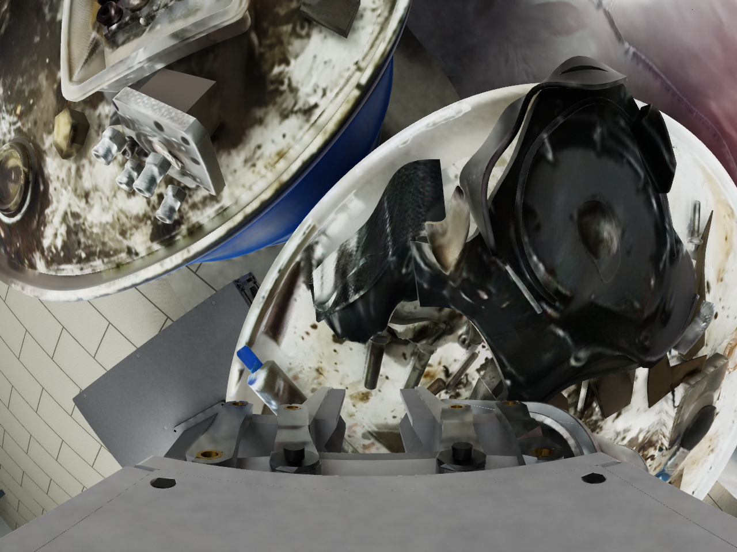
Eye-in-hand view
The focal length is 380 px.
Looking at this photo, what's the depth of the gray pump flange at pixel (174, 145)? (Unit: centimetres) Answer: 18.0
What's the distance to the spot at pixel (625, 446) from the camera position? (Unit: centimetres) Answer: 24.3
Which is at a greater distance from the camera, the spot at pixel (633, 223) or the bolt at pixel (378, 352)? Answer: bolt at pixel (378, 352)
Seen from the camera, which is farther off, the dark bush at pixel (110, 15) or the blue handled brush at pixel (699, 430)? Answer: blue handled brush
What's the 3D distance the dark brown scrap at pixel (680, 372) to the blue handled brush at pixel (699, 430)? (Unit: centimetres) Answer: 8.4
How far off is the bolt at pixel (378, 352) from the gray pump flange at pixel (174, 145)? (Unit: centimetres) Answer: 18.4
